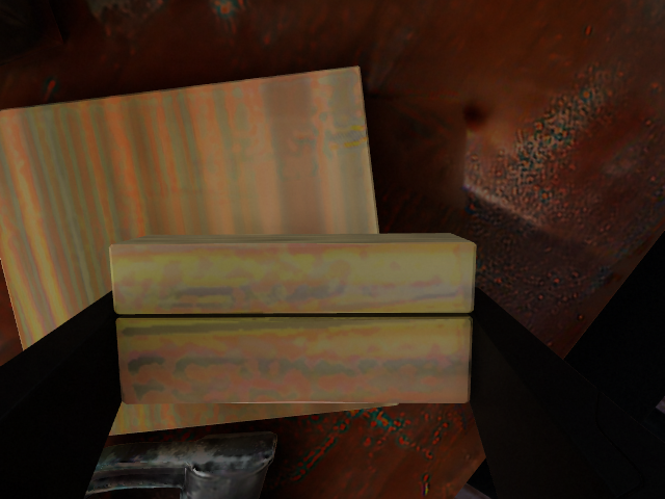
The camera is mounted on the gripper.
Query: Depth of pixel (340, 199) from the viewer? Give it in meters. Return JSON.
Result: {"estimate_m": 0.147}
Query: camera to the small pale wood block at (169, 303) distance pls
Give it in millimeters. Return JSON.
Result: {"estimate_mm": 86}
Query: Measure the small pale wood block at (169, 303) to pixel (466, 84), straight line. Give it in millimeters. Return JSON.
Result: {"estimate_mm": 133}
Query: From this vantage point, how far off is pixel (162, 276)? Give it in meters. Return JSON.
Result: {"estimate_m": 0.086}
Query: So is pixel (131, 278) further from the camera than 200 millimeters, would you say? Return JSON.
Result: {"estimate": false}
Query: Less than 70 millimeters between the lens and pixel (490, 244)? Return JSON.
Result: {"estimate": false}
